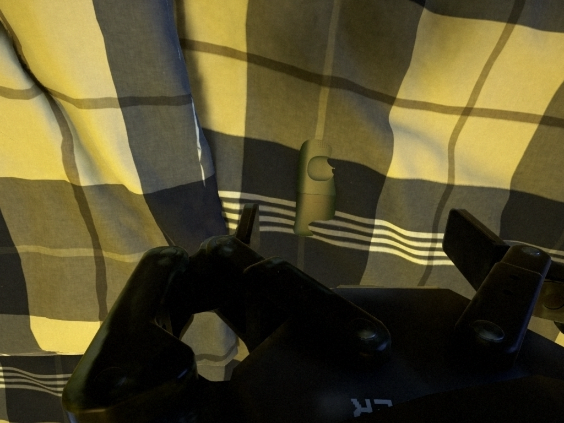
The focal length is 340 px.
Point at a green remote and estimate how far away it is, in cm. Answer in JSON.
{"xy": [320, 192], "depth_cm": 36.5}
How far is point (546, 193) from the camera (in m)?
0.379
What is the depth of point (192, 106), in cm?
30.5
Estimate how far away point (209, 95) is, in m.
0.342
